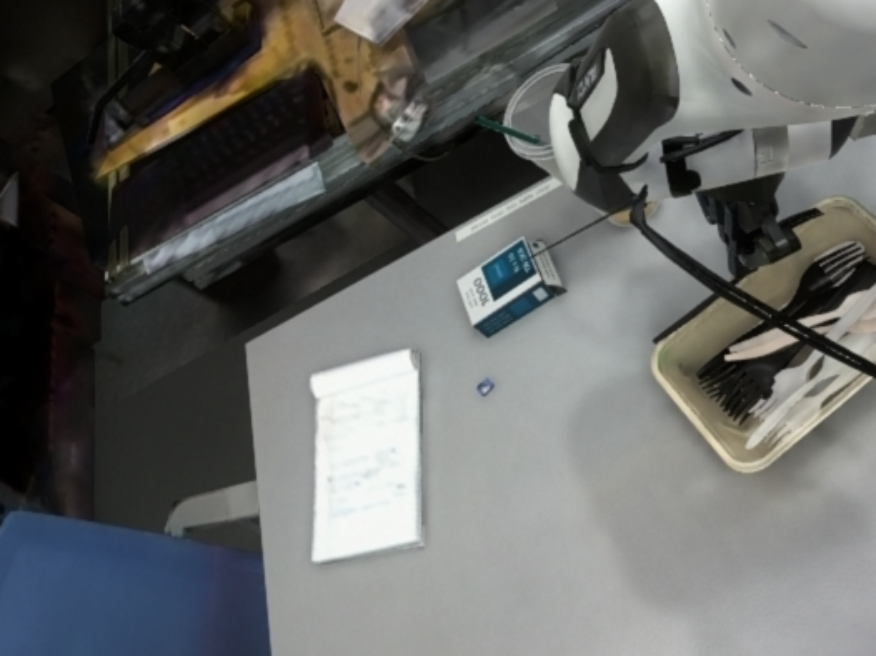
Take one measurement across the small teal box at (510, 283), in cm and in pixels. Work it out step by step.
True size ~ 10.0 cm
Endpoints: (466, 310), (551, 260)
Apparent size = sqrt((551 - 466)**2 + (310 - 260)**2) = 99 px
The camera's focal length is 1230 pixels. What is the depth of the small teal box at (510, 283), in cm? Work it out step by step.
Depth = focal length * true size / apparent size = 1230 * 10.0 / 99 = 124.2 cm
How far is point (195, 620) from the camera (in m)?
1.437
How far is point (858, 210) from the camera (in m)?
1.005
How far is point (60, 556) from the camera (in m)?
1.370
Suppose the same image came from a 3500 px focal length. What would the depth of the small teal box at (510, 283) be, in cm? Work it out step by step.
Depth = focal length * true size / apparent size = 3500 * 10.0 / 99 = 353.5 cm
